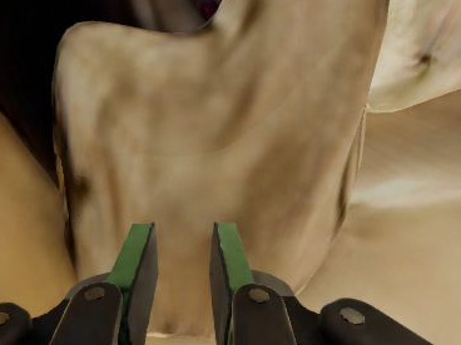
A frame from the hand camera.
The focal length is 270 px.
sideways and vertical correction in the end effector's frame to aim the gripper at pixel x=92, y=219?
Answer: left: 7.2 cm, then down: 2.7 cm
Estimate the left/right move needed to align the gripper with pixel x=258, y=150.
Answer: right: 3.3 cm
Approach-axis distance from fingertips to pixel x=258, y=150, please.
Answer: 2.5 cm
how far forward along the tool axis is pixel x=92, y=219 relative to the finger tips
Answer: 8.8 cm
